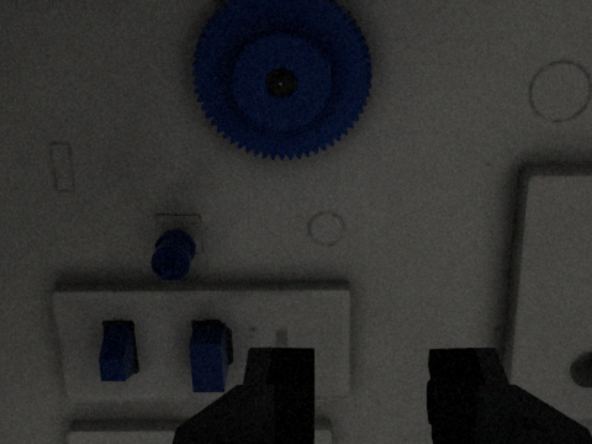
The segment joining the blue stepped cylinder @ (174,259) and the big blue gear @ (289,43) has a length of 8.7 cm.
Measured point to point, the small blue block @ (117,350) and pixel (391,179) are 12.3 cm apart.
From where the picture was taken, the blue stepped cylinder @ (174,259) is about 30.8 cm away.
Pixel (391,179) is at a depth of 32.2 cm.
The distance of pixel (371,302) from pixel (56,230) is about 12.7 cm.
